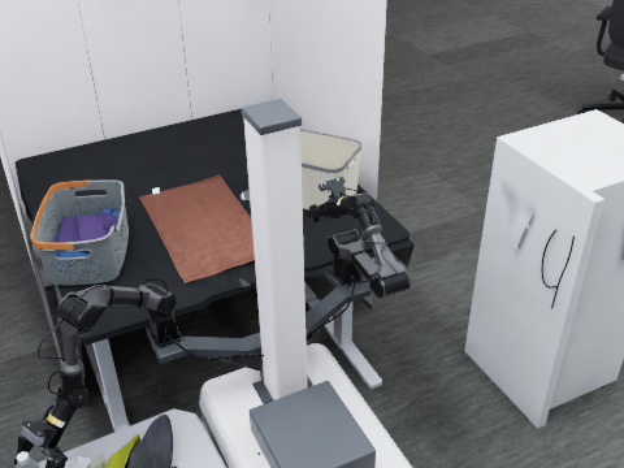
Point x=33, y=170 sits 3.06 m from the camera.
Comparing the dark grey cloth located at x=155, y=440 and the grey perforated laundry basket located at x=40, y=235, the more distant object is the grey perforated laundry basket.
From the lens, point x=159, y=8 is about 3.10 m away.
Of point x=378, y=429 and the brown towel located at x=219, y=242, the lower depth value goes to point x=378, y=429.
